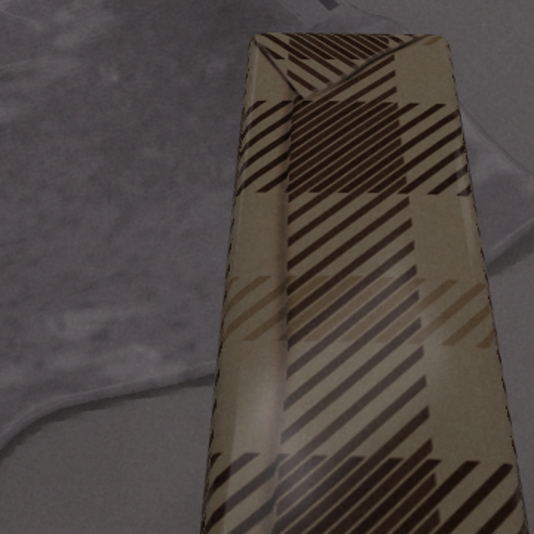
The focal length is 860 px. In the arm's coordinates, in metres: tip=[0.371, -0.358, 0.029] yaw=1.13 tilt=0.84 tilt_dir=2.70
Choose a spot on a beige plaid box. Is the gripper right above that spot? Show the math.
Beige plaid box: pixel (359, 198)
Where the gripper would land: below the image
Error right in the image ≈ 0.000 m
Error up in the image ≈ 0.029 m
Image right, in the arm's axes = (cos(yaw), sin(yaw)) = (cos(1.13), sin(1.13)) = (0.427, 0.904)
Image up, in the arm's axes = (-sin(yaw), cos(yaw)) = (-0.904, 0.427)
Move = error right × image right + error up × image up = 0.000 × (0.427, 0.904) + 0.029 × (-0.904, 0.427) = (-0.026, 0.012) m
Target = tip + move = (0.371, -0.358) + (-0.026, 0.012) = (0.345, -0.346) m
Distance to move = √((-0.026)² + 0.012²) = 0.029 m
Lined up (within 0.02 m)? 0.029 ≥ 0.02, so no
